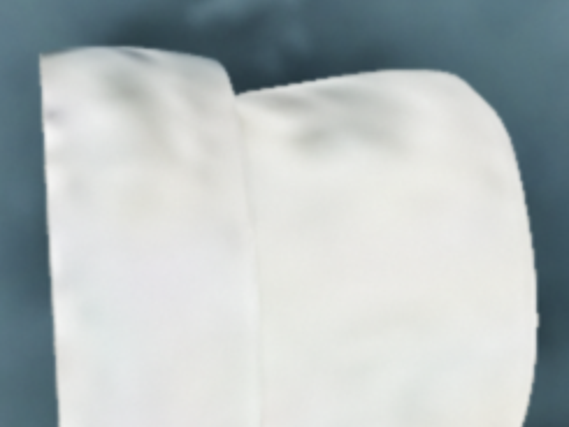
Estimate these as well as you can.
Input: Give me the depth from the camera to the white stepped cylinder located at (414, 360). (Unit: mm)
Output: About 169 mm
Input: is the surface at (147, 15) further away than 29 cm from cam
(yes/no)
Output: No
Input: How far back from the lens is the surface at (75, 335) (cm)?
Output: About 15.9 cm
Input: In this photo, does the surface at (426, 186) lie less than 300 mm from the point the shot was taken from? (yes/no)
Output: Yes
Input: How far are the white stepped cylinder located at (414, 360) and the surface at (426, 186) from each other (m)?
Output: About 0.018 m
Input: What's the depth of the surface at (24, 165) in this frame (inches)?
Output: About 8.4 in
